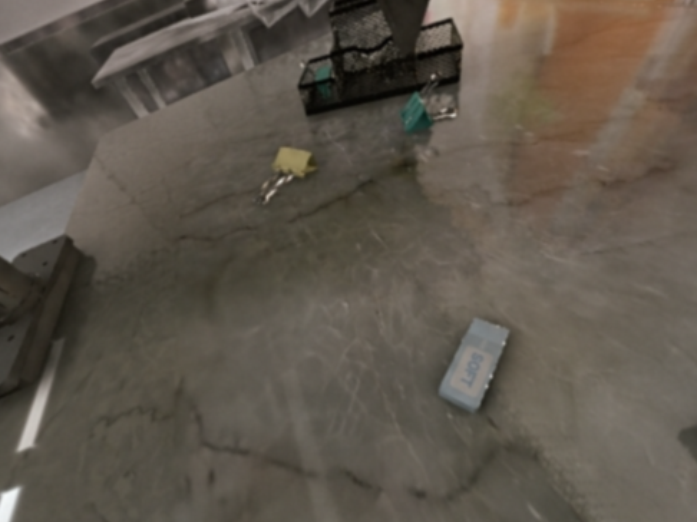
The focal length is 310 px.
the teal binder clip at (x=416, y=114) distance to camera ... 14.0 in
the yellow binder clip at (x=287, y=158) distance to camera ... 14.1 in
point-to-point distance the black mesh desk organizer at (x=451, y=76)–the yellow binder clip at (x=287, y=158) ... 9.1 in
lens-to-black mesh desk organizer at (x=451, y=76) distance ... 16.3 in
